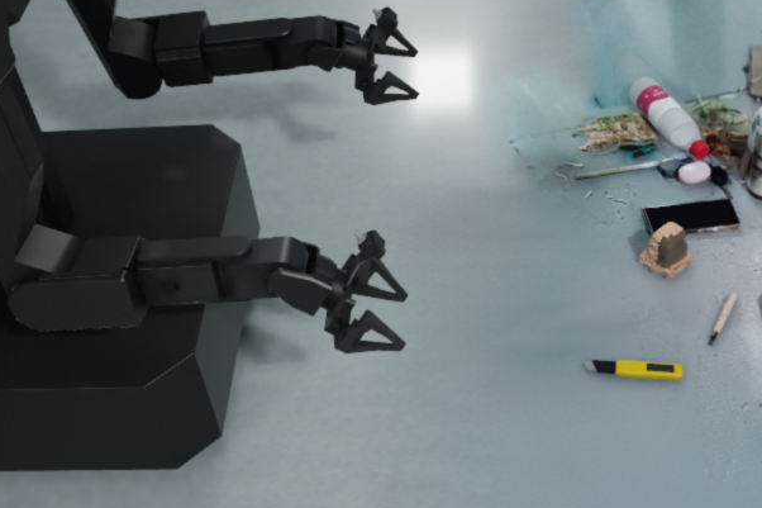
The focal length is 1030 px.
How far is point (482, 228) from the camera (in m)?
2.004
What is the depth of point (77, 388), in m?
1.484
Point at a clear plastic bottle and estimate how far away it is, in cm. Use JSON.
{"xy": [658, 99], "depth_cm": 213.7}
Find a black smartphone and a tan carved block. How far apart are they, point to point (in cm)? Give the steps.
Black smartphone: at (717, 217), depth ≈ 195.3 cm
Tan carved block: at (670, 251), depth ≈ 182.8 cm
Offset in the image plane ≈ 13.9 cm
Depth offset = 195.3 - 182.8 = 12.5 cm
Total distance = √(offset in the image plane² + depth offset²) = √(13.9² + 12.5²) = 18.7 cm
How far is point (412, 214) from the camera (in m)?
2.051
